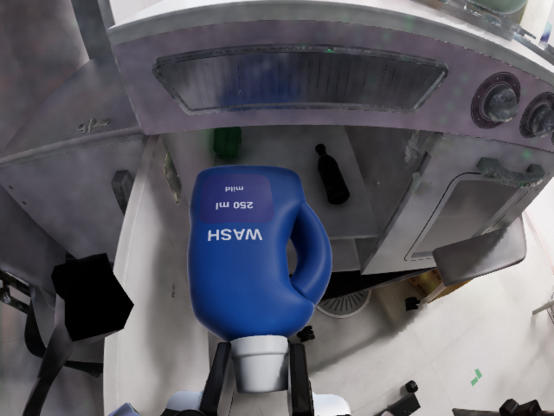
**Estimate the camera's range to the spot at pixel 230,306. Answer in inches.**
3.9

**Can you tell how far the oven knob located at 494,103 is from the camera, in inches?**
5.6

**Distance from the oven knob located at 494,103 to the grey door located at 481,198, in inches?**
6.9

